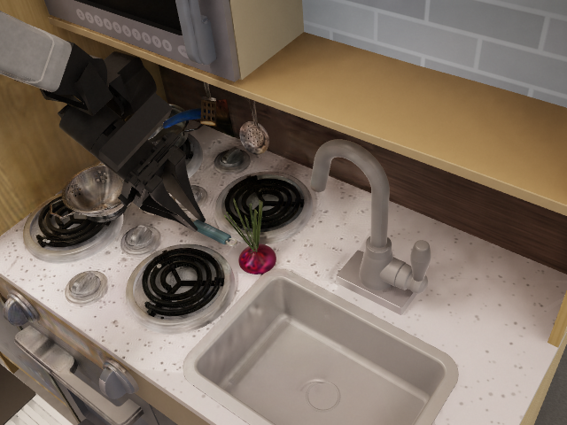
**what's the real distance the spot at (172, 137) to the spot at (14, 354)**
0.743m

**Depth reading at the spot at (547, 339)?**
0.701m

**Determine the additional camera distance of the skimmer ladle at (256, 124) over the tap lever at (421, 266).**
0.174m

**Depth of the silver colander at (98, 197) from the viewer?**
0.888m

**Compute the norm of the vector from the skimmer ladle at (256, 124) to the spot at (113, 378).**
0.370m

